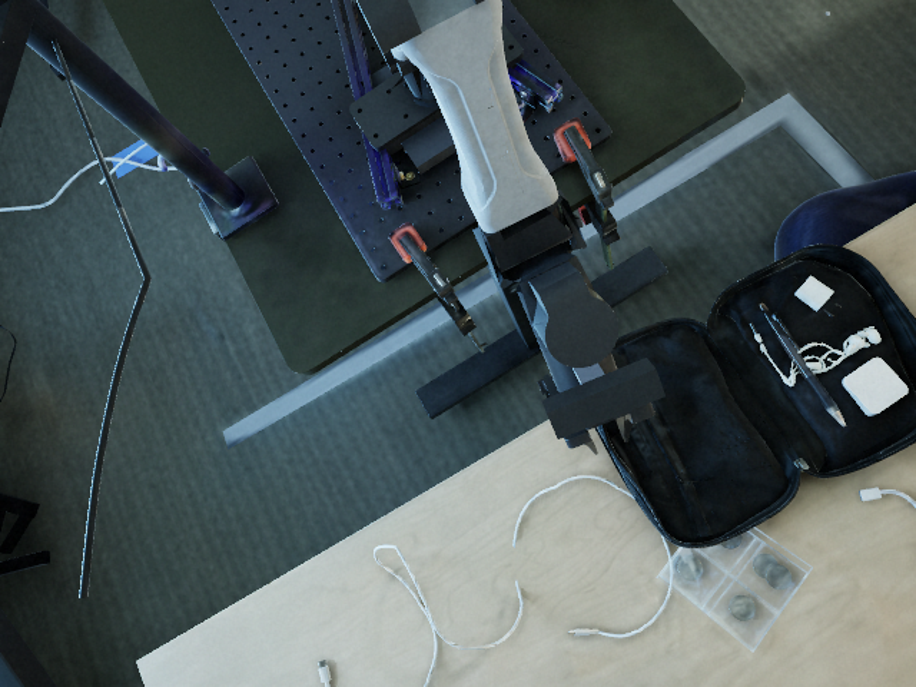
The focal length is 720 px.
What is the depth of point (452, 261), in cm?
80.3
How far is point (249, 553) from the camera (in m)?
1.61
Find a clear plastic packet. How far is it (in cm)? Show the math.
Location: (749, 571)
Edges: (704, 615), (765, 533)
Size in the image = sqrt((765 - 704)**2 + (615 - 533)**2) = 102 px
True size ~ 10.1 cm
Depth = focal length * true size / size in the image = 720 * 10.1 / 102 = 71.3 cm
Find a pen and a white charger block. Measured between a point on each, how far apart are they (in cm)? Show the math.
Pen: at (790, 345), depth ~ 73.1 cm
White charger block: at (875, 375), depth ~ 70.1 cm
Difference across the image ~ 7.5 cm
Depth difference = 73.1 - 70.1 = 3.0 cm
Distance = sqrt(difference across the image**2 + depth difference**2) = sqrt(7.5**2 + 3.0**2) = 8.1 cm
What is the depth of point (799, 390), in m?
0.72
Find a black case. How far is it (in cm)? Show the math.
Location: (743, 465)
Edges: (717, 297), (804, 472)
Size in the image = sqrt((804 - 717)**2 + (472 - 297)**2) = 195 px
True size ~ 19.8 cm
Depth = focal length * true size / size in the image = 720 * 19.8 / 195 = 73.1 cm
